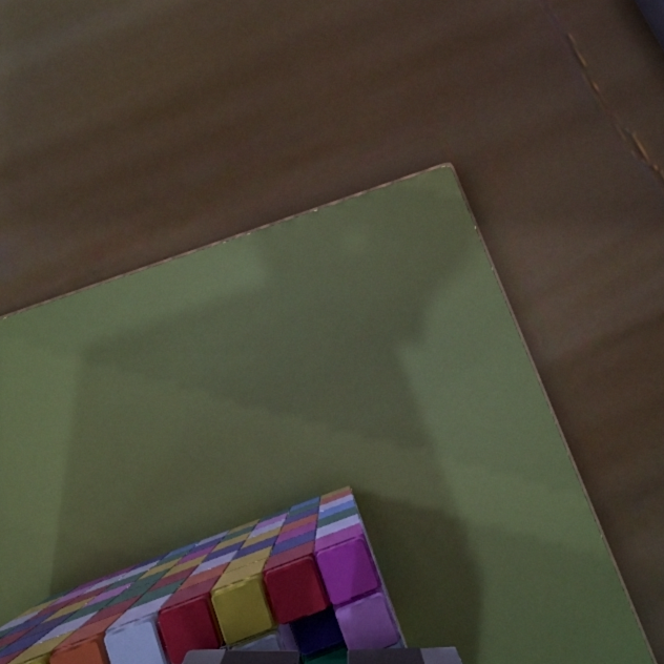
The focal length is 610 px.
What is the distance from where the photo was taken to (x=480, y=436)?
0.157 m

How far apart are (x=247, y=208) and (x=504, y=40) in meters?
0.090

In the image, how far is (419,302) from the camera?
0.530ft

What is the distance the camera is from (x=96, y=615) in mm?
103

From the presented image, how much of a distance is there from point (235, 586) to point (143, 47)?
0.155 metres

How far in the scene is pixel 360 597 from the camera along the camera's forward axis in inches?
3.46

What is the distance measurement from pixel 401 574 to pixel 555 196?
4.33 inches

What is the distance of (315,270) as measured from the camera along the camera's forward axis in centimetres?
16.3

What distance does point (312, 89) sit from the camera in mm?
175

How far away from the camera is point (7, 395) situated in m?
0.158

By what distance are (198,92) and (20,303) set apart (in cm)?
7.7

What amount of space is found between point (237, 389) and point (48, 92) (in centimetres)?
10.2

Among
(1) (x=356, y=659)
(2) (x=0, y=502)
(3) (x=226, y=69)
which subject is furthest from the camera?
(3) (x=226, y=69)

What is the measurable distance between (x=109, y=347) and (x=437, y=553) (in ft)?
0.328

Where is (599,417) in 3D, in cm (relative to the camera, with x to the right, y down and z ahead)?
(7.1, 2.3, 16.1)

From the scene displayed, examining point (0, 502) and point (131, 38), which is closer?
point (0, 502)

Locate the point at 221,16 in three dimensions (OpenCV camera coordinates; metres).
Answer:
(-0.033, -0.093, 0.178)

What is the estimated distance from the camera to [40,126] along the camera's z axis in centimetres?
17.3

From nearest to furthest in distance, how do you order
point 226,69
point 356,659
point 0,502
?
1. point 356,659
2. point 0,502
3. point 226,69

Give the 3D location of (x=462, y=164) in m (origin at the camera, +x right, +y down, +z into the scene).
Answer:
(0.037, -0.047, 0.171)

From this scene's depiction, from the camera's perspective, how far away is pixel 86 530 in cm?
15.3

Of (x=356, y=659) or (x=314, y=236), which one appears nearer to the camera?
(x=356, y=659)
